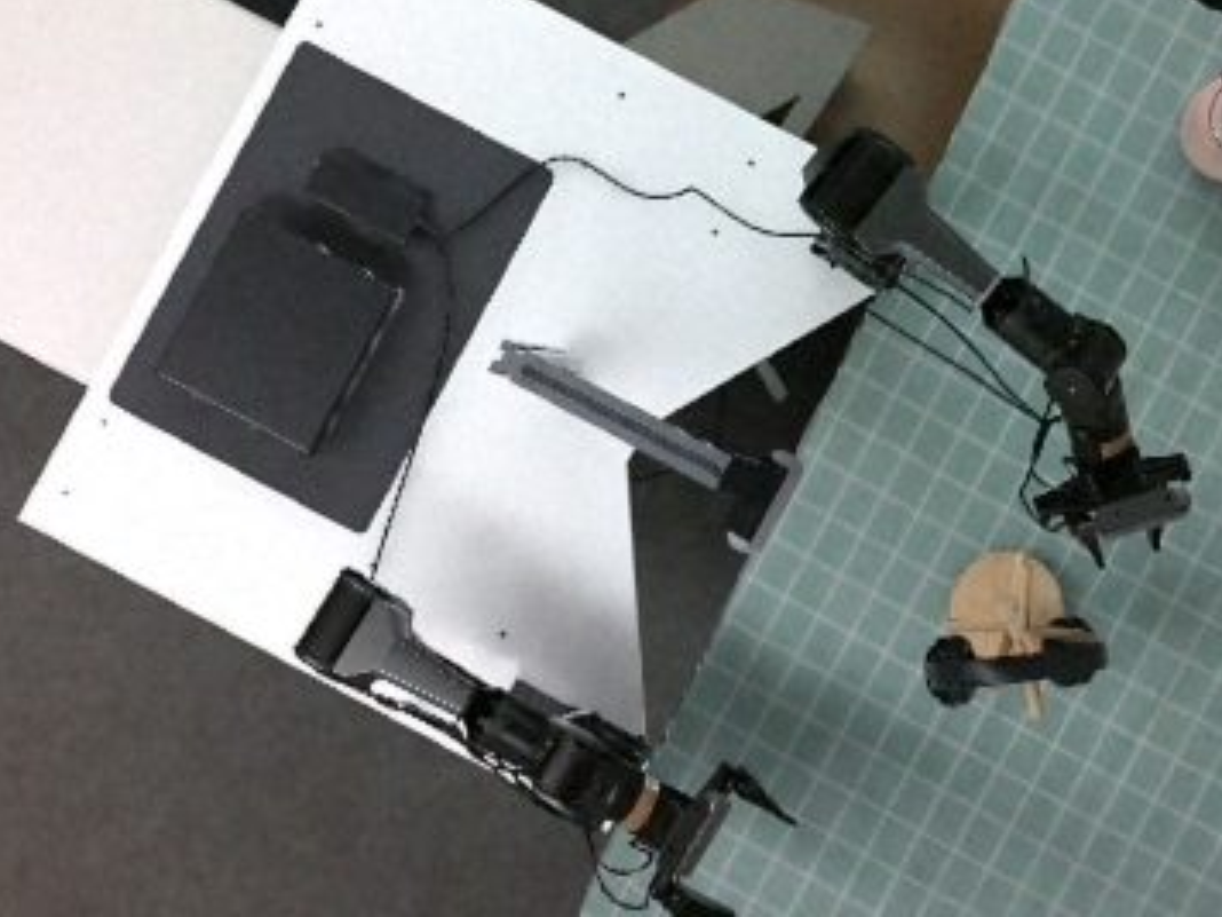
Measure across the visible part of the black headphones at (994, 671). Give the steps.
Actual span: about 16.5 cm
Edge pixels: (924, 671), (1094, 671)
Span in pixels = 1094 - 924 = 170 px
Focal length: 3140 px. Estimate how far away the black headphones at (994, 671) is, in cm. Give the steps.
Distance from the camera = focal length * actual span / span in pixels = 3140 * 16.5 / 170 = 304.8 cm
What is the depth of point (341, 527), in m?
3.179
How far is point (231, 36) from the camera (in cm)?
324.6
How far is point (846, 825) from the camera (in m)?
3.223
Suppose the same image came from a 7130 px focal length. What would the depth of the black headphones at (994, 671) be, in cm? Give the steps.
Distance from the camera = focal length * actual span / span in pixels = 7130 * 16.5 / 170 = 692.0 cm
